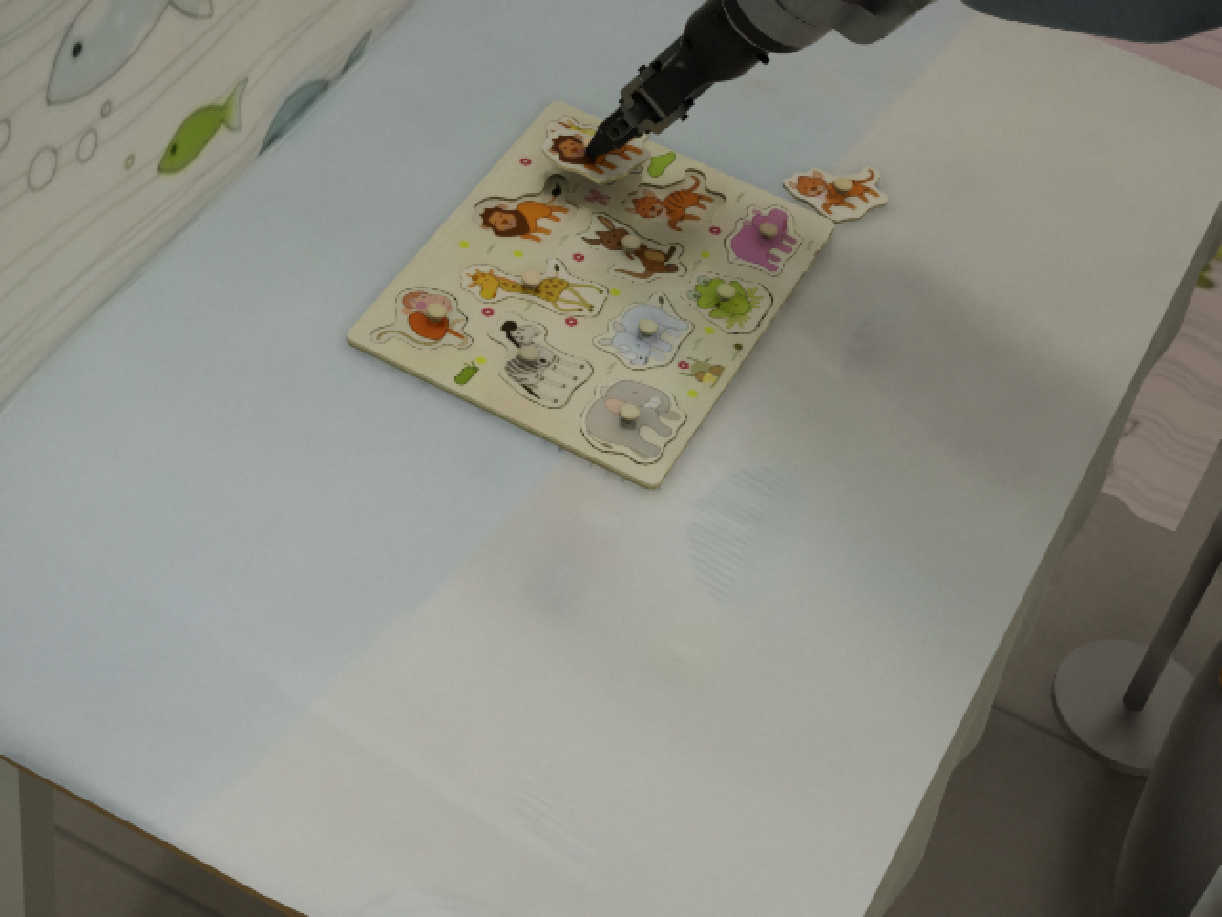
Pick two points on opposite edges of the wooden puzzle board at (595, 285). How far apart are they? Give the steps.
Physical span: about 21.8 cm
Edges: (450, 215), (746, 358)
Span in the image = sqrt((746 - 450)^2 + (358 - 215)^2) = 329 px
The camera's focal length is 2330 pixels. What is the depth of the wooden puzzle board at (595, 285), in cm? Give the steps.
Distance from the camera = focal length * physical span / span in the image = 2330 * 21.8 / 329 = 154.4 cm
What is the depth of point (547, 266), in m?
1.50
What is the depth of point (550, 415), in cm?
140.7
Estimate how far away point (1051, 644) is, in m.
2.35
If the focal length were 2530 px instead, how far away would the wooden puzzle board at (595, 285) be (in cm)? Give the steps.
Distance from the camera = focal length * physical span / span in the image = 2530 * 21.8 / 329 = 167.6 cm
